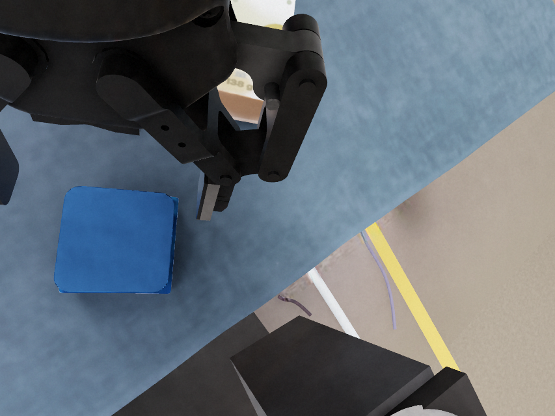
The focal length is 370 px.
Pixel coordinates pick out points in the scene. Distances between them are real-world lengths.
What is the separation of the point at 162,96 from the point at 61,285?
0.152 m

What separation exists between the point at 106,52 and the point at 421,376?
344 mm

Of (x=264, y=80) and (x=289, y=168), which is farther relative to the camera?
(x=289, y=168)

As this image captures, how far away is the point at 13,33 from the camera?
64 mm

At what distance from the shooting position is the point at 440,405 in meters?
0.300

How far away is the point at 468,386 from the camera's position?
0.310 metres

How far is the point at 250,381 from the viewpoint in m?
0.494

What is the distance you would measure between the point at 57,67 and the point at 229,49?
0.046 meters

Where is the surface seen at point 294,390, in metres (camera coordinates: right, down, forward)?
(0.019, 0.202, 0.409)

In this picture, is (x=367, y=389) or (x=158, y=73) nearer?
(x=158, y=73)

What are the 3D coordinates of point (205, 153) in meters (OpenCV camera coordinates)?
(-0.024, -0.018, 0.127)

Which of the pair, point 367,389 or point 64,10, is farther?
point 367,389

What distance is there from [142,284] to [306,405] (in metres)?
0.238

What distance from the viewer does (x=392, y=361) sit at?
369 millimetres

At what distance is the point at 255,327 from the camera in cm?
84.3

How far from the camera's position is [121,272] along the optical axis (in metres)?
0.216

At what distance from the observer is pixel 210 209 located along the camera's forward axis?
0.571 feet
